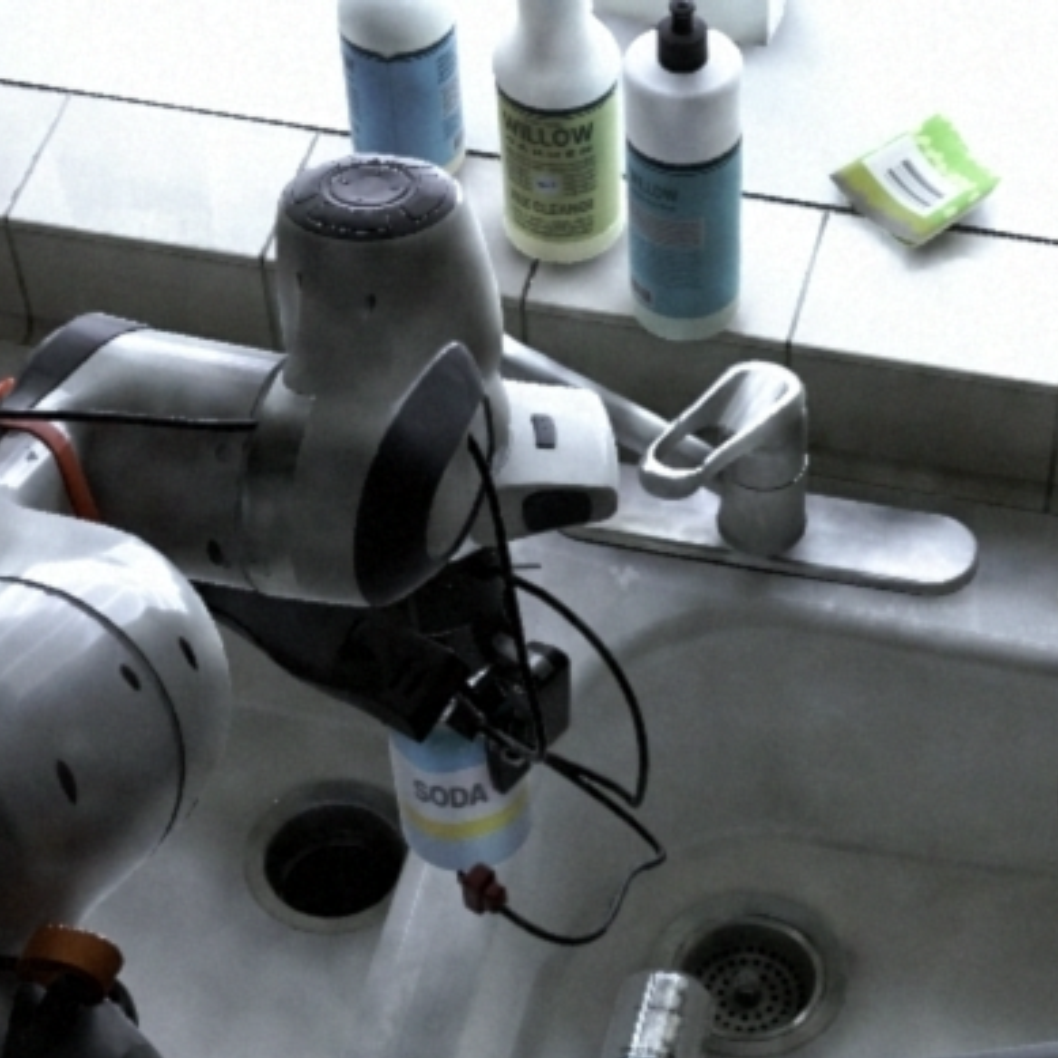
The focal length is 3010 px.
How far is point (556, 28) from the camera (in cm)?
158.7
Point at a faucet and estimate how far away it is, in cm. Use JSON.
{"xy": [771, 523], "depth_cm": 166.1}
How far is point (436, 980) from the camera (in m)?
1.533
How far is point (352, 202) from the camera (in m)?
1.175
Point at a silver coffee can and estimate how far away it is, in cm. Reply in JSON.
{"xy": [664, 1007], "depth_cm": 168.8}
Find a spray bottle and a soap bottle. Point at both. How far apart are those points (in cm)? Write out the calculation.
Spray bottle: pixel (550, 91), depth ~ 160.4 cm
Soap bottle: pixel (675, 278), depth ~ 162.7 cm
Difference in the image plane ~ 11.7 cm
Depth difference = 162.7 - 160.4 = 2.3 cm
Distance = sqrt(difference in the image plane**2 + depth difference**2) = sqrt(11.7**2 + 2.3**2) = 11.9 cm
